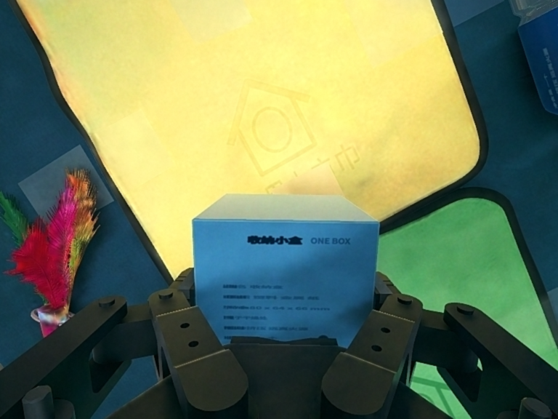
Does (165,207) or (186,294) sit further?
(165,207)

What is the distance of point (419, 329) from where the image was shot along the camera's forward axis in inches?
3.96

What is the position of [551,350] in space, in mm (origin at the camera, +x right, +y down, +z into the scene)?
(249, 129, 270)

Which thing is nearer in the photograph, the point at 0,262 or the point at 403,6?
the point at 403,6

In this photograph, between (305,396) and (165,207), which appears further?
(165,207)

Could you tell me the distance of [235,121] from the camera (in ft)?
0.769

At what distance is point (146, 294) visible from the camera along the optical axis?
0.274m

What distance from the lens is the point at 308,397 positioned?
2.57 inches

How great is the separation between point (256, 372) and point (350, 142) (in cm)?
19.7

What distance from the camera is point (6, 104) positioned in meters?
0.242

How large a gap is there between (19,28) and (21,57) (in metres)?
0.020

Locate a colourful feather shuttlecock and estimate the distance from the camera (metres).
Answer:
(70, 227), 0.238 metres

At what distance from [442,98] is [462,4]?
0.068 metres

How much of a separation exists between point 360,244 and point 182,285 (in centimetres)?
7.2

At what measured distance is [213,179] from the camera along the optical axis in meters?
0.244

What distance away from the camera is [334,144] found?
0.773ft

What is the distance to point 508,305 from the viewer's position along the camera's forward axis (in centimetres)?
26.1

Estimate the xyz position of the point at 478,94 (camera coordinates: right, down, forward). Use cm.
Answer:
(15.6, -9.0, 23.1)
